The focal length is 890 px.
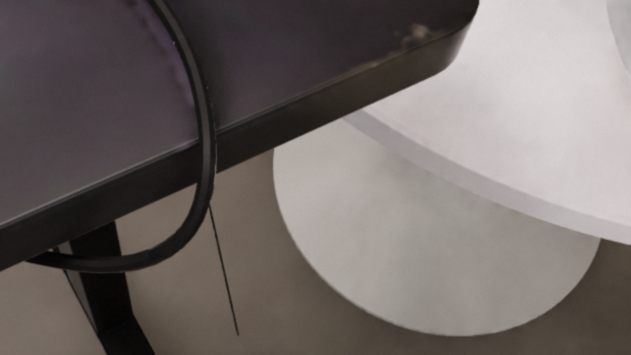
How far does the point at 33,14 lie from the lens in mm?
268

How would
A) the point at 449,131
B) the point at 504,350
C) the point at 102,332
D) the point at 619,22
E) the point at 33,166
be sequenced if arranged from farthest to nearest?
1. the point at 504,350
2. the point at 102,332
3. the point at 449,131
4. the point at 619,22
5. the point at 33,166

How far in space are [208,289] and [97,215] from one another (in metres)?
1.050

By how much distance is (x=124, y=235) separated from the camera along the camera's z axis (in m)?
1.316

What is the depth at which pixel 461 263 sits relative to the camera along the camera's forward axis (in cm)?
133.1

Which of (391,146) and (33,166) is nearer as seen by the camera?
(33,166)

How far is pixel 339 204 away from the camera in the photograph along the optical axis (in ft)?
4.458

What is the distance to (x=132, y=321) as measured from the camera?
3.778ft

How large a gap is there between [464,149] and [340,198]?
795 mm

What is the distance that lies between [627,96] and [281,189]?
2.670ft

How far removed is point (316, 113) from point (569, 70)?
0.379 meters

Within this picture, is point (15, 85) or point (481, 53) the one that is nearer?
point (15, 85)

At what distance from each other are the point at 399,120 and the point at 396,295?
30.15 inches

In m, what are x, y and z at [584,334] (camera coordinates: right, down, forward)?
(0.401, 0.235, 1.330)

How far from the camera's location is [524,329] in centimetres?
132.2

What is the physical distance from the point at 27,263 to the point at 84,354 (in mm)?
161

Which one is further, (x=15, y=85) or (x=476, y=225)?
(x=476, y=225)

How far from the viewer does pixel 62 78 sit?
258mm

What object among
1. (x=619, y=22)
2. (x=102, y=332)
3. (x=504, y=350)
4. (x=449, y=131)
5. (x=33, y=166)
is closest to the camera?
(x=33, y=166)

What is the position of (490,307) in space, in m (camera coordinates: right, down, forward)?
(0.259, 0.192, 1.319)

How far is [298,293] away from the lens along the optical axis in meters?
1.306

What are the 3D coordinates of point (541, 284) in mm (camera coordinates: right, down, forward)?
(342, 162, 1347)

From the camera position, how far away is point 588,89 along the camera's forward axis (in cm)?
60.6
